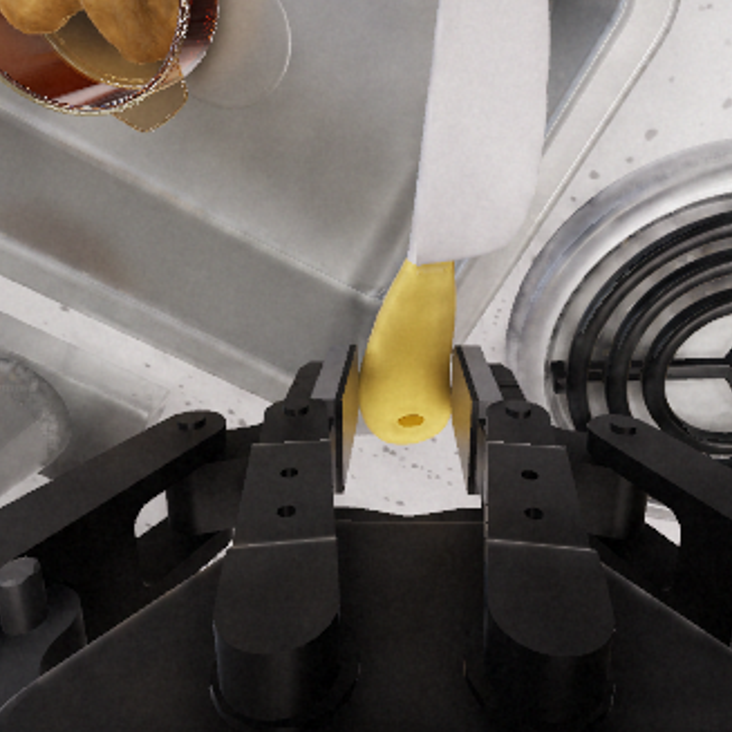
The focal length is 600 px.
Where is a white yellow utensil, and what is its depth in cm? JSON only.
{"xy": [408, 399], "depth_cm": 15.8}
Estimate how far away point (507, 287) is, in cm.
19.1
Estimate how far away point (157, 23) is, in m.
0.21
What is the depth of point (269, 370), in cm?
21.0
